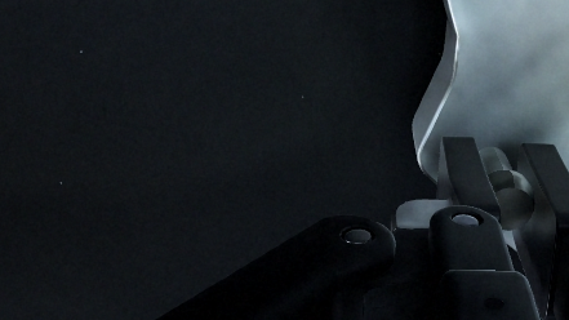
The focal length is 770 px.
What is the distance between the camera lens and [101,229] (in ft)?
0.72

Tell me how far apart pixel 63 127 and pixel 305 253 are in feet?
0.37

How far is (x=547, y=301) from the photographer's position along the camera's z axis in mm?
138

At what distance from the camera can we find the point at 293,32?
190 mm

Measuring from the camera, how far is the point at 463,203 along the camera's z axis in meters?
0.14

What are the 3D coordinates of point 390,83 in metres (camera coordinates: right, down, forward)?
(0.027, -0.019, 0.193)

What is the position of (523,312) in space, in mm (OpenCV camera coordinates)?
(30, 19, 94)

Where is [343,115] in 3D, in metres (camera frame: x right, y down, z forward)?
(0.015, -0.011, 0.197)

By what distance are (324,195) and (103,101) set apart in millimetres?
62

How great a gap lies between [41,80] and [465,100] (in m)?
0.11

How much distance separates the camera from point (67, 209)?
217mm

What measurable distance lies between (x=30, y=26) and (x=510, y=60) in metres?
0.12

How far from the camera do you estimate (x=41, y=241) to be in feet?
0.73

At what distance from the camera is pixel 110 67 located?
19.9 cm

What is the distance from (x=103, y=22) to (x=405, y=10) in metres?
0.07

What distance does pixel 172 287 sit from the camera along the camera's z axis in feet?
0.73

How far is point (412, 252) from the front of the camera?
0.13 metres
